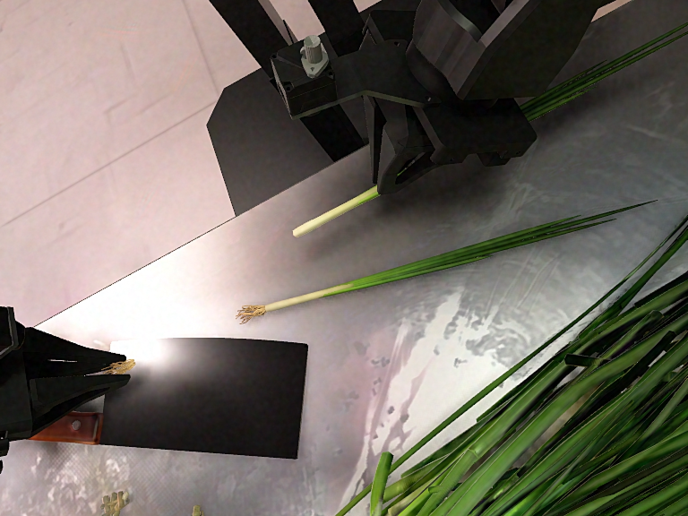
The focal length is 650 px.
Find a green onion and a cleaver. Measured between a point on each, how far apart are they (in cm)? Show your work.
Green onion: pixel (544, 100), depth ≈ 42.0 cm
Cleaver: pixel (253, 410), depth ≈ 49.6 cm
Offset in the image plane ≈ 29.5 cm
Depth offset = 49.6 − 42.0 = 7.6 cm
Distance = √(offset in the image plane² + depth offset²) = √(29.5² + 7.6²) = 30.5 cm
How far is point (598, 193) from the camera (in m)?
0.463
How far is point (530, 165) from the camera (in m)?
0.486
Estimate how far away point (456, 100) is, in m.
0.336
